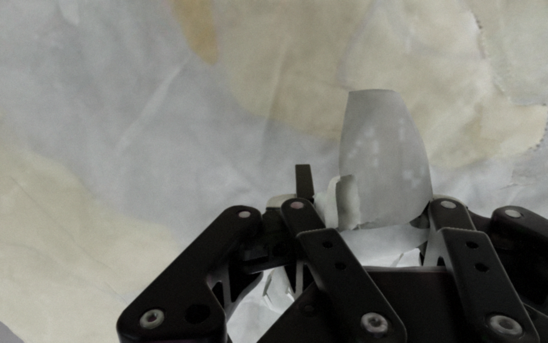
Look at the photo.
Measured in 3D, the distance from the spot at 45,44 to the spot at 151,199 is 120 mm.
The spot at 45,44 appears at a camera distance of 196 mm.
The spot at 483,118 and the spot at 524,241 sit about 149 mm from each other.
